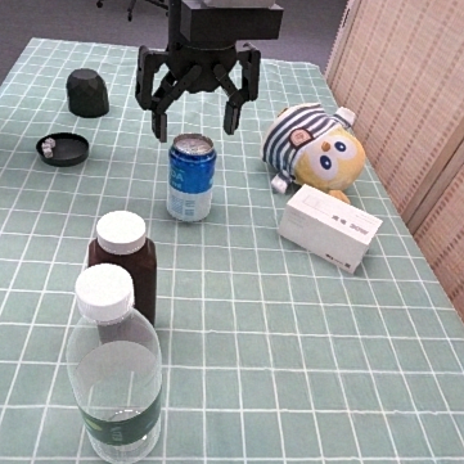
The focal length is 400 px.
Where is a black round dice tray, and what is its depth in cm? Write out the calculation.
Position in the image: (77, 148)
Edges: (36, 149), (89, 149)
Span in pixels = 89 - 36 = 53 px
Physical span ~ 8.5 cm
Distance from the camera = focal length * physical span / span in pixels = 400 * 8.5 / 53 = 64.2 cm
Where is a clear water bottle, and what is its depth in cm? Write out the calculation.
Position in the image: (108, 396)
Edges: (73, 392), (161, 374)
Span in pixels = sqrt((161 - 73)**2 + (392 - 374)**2) = 90 px
Physical span ~ 5.9 cm
Distance from the camera = focal length * physical span / span in pixels = 400 * 5.9 / 90 = 26.2 cm
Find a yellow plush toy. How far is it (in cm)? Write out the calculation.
Position in the image: (334, 160)
Edges: (262, 141), (364, 159)
Span in pixels = sqrt((364 - 262)**2 + (159 - 141)**2) = 104 px
Physical span ~ 16.2 cm
Distance from the camera = focal length * physical span / span in pixels = 400 * 16.2 / 104 = 62.3 cm
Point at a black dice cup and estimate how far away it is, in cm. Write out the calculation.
Position in the image: (81, 82)
Edges: (66, 95), (107, 90)
Span in pixels = sqrt((107 - 66)**2 + (95 - 90)**2) = 41 px
Physical span ~ 7.4 cm
Distance from the camera = focal length * physical span / span in pixels = 400 * 7.4 / 41 = 72.2 cm
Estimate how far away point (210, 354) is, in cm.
44.9
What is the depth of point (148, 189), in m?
0.631
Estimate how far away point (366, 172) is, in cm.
73.4
